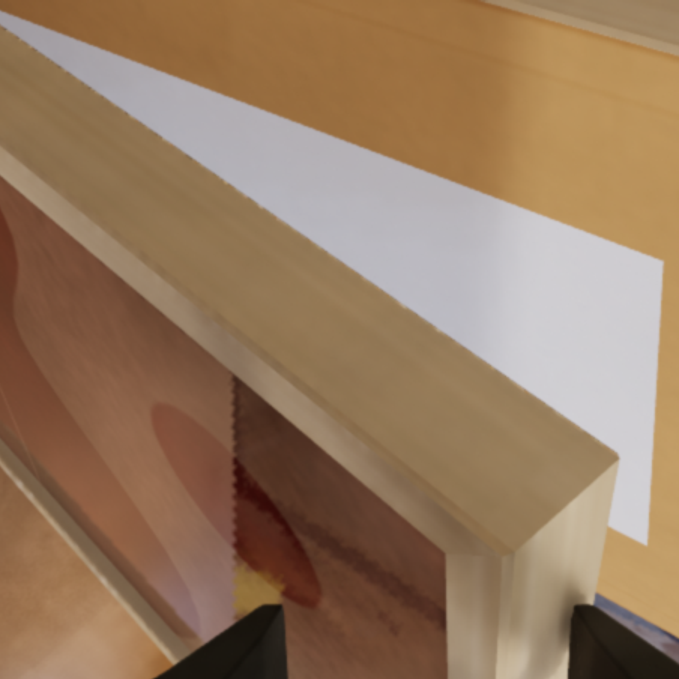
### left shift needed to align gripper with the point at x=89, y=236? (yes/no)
yes

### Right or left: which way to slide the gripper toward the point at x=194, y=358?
left

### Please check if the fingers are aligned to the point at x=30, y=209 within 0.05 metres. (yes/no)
no

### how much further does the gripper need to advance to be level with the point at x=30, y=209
roughly 71 millimetres

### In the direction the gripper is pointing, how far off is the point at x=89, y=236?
roughly 36 millimetres

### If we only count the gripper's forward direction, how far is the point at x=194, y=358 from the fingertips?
roughly 39 millimetres

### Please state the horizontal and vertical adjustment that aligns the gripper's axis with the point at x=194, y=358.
left by 37 millimetres; up by 26 millimetres

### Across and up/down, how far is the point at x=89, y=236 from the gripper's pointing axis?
left by 50 millimetres; up by 47 millimetres

